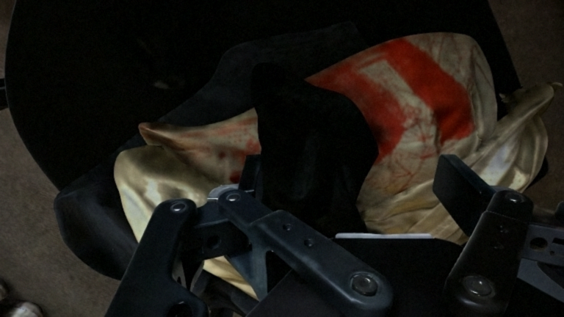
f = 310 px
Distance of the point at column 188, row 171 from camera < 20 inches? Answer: yes
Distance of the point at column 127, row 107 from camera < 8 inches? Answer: no
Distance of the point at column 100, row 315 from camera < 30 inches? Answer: no
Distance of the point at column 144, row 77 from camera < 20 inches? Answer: yes
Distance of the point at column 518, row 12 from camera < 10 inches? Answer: no
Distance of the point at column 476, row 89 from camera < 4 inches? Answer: no
